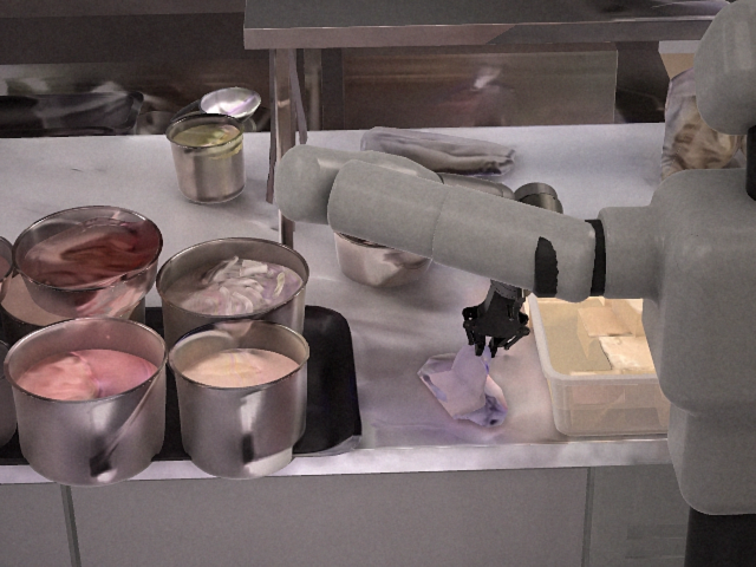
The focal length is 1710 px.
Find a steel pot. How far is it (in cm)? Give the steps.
Position in the image: (243, 427)
Opposite edges: (239, 318), (239, 479)
Apparent size = 479 - 318 = 161 px
True size: about 21.8 cm
Distance = focal length * true size / apparent size = 1710 * 21.8 / 161 = 231.5 cm
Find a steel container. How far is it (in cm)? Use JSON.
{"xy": [207, 184], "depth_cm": 275.8}
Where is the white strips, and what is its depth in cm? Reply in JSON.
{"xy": [240, 280], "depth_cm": 234.3}
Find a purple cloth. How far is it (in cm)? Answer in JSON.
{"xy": [462, 389], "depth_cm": 231.2}
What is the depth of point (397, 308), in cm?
251.1
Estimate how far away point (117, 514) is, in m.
2.356
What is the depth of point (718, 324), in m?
1.774
